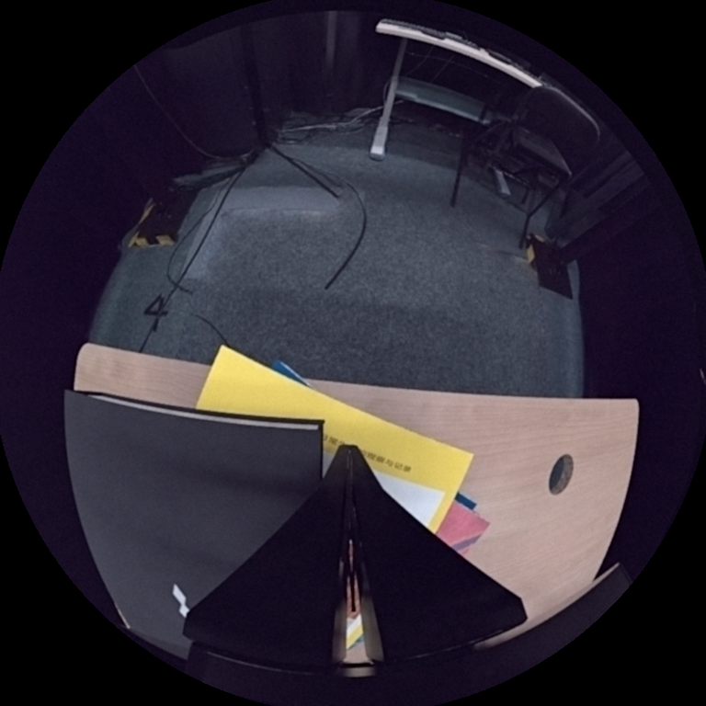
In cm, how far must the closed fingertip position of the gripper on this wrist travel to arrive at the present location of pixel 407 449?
3.7

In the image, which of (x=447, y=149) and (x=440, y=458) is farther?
(x=447, y=149)

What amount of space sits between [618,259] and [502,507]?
156.9 centimetres

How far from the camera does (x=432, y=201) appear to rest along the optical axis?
1018mm

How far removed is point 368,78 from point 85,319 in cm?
213.1

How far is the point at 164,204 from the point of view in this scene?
85.4 cm

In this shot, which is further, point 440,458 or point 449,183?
point 449,183

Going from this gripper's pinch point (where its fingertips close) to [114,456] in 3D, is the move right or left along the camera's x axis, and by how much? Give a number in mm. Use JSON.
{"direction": "left", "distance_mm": 103}

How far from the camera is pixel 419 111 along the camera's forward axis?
1073 millimetres

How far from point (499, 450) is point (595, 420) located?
174 millimetres

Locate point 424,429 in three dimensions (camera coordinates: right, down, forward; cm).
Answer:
(5.4, 5.8, 17.9)

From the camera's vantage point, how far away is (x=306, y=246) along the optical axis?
2.990 ft

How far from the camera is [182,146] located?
74.3 cm

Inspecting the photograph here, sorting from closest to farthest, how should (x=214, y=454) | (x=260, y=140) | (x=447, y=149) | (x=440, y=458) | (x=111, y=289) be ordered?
(x=214, y=454), (x=440, y=458), (x=111, y=289), (x=260, y=140), (x=447, y=149)

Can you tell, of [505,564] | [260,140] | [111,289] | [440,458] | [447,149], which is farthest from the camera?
[447,149]

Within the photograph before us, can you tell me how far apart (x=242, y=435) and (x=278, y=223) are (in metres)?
1.054

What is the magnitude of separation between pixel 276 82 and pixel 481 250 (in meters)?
1.388

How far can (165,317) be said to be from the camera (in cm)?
81.1

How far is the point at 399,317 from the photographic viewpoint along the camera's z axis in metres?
0.897

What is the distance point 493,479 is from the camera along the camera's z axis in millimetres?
177

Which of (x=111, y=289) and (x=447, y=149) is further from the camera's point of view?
(x=447, y=149)

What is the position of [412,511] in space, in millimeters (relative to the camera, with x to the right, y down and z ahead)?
(31, 82, 108)

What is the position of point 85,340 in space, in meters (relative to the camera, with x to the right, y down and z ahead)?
(-1.326, -0.061, 0.719)

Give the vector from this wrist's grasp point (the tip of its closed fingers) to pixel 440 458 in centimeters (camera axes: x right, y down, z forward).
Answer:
(4.7, 1.2, 2.2)

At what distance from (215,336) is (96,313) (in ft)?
2.648

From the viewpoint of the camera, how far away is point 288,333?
2.786 ft

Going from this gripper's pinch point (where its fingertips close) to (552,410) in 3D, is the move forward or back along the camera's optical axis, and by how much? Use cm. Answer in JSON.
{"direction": "forward", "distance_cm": 10.1}
